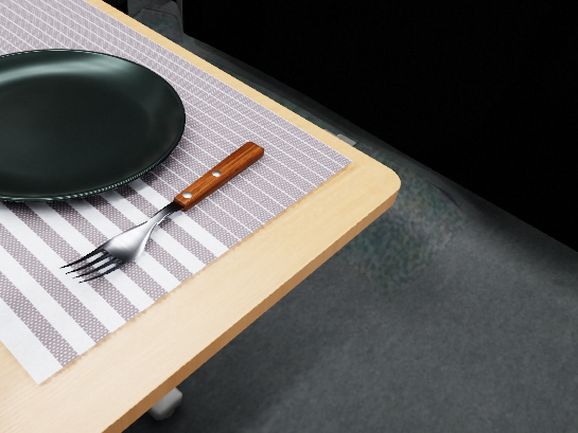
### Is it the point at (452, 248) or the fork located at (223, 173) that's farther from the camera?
The point at (452, 248)

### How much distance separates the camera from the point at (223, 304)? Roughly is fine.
38 centimetres

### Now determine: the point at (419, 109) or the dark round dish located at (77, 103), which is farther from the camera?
The point at (419, 109)

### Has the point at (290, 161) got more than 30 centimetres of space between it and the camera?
Yes

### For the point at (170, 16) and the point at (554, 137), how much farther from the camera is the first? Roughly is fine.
92 centimetres

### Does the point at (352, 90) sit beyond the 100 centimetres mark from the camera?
Yes

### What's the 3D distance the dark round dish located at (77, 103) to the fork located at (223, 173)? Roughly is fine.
15 centimetres

